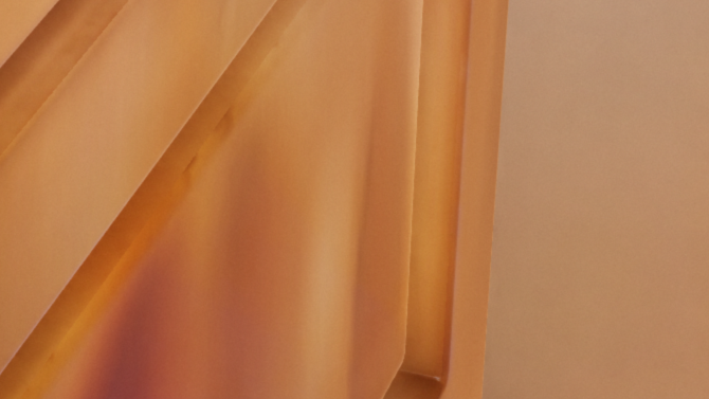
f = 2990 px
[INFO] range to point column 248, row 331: 61.0 cm
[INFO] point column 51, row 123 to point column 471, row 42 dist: 27.9 cm
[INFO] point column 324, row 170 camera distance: 64.1 cm
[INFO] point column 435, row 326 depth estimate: 77.2 cm
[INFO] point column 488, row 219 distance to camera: 79.1 cm
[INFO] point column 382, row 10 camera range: 66.0 cm
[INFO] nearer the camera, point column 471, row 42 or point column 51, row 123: Point column 51, row 123
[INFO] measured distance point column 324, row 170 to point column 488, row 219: 15.6 cm
